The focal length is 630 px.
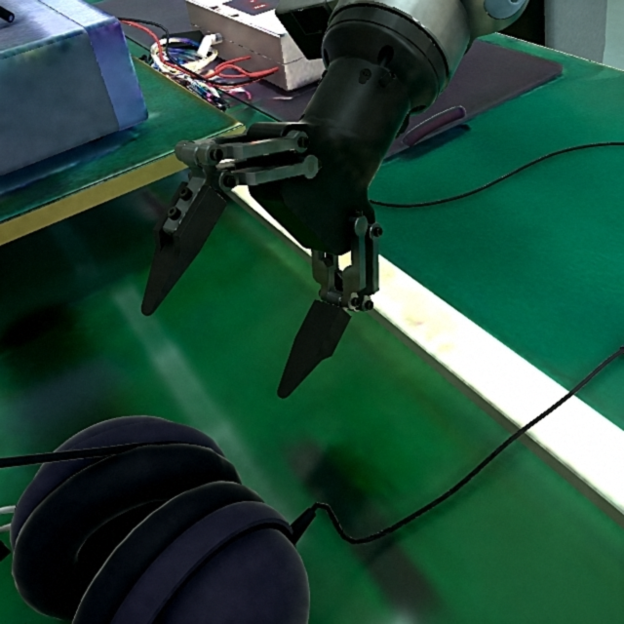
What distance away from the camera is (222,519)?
0.24 m

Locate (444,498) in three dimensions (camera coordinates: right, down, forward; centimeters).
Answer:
(7.1, 10.0, 33.5)

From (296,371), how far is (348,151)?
12.1cm

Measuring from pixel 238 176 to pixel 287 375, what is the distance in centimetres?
12.3

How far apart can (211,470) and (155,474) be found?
1.06 inches

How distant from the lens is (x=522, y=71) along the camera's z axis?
2.289 ft

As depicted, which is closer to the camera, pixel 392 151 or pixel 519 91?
pixel 392 151

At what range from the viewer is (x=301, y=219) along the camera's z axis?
12.16 inches

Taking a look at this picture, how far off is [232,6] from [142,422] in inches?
24.97

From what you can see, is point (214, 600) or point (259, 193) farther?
point (259, 193)

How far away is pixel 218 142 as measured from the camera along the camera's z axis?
0.29 metres

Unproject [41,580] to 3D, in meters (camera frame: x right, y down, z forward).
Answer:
(-0.112, 0.111, 0.259)

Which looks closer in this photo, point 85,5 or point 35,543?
point 35,543

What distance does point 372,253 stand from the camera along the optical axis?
0.35 metres

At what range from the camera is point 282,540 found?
0.838 feet

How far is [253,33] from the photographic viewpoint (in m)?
0.71

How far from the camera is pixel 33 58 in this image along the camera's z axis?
45.8 centimetres
